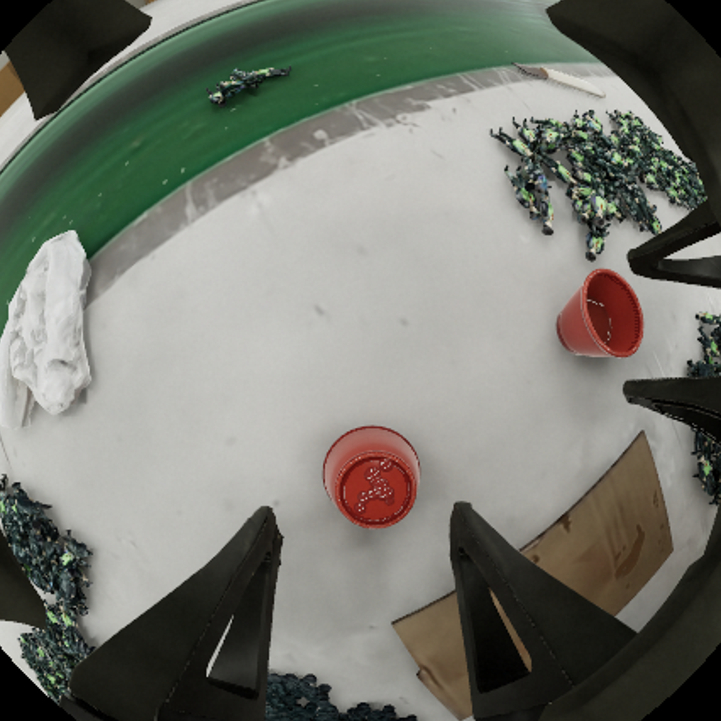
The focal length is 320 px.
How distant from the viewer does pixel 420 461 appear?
0.124m

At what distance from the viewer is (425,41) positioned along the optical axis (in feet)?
0.612

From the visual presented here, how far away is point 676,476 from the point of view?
0.391ft

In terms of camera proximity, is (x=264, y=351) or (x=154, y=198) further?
(x=154, y=198)

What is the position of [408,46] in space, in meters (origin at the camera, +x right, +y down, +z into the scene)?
(0.043, -0.276, 0.183)

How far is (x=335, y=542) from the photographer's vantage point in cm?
11.7

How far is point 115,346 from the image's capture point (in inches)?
5.14

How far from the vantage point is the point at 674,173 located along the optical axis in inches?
5.87

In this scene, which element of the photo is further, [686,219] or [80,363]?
[80,363]

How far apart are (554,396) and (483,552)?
0.300 ft

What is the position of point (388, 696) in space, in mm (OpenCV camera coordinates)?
(15, 175, 100)

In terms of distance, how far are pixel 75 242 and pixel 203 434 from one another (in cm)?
14.3

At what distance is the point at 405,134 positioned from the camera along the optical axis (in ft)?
0.502

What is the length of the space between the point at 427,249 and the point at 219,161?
0.131 m

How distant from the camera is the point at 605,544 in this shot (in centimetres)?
11.2

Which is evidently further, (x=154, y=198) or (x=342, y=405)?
(x=154, y=198)

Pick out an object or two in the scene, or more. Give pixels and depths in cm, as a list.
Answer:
- white cloth rag [46,361]: 10.5 cm
- upturned red cup [388,467]: 9.3 cm

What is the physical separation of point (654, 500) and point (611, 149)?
24.5cm
